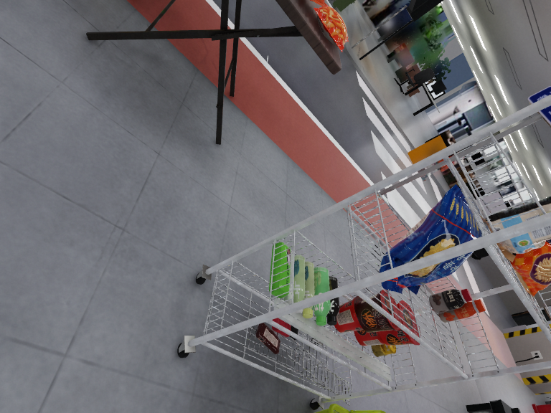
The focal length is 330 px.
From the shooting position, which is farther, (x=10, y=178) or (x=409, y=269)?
(x=10, y=178)

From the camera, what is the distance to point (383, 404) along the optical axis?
1.83m

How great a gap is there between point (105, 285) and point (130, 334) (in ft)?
0.52

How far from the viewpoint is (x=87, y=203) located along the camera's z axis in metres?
1.02

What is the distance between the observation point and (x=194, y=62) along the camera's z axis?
185.8 cm

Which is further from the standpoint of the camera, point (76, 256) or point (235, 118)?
point (235, 118)

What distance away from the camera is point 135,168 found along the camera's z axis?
3.990 feet

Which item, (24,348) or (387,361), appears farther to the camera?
(387,361)

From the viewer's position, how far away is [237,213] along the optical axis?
5.134ft

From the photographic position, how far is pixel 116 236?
41.15 inches

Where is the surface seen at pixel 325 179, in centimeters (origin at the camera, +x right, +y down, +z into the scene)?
(38.9, -21.0, 260.2)

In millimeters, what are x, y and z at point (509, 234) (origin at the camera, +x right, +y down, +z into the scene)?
(394, 48, 562)

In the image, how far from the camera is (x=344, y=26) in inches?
47.96

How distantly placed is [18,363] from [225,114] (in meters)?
1.46

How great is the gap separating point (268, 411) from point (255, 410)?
71 mm

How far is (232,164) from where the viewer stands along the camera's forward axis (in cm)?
170.7

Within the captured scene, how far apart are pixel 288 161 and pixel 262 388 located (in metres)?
1.40
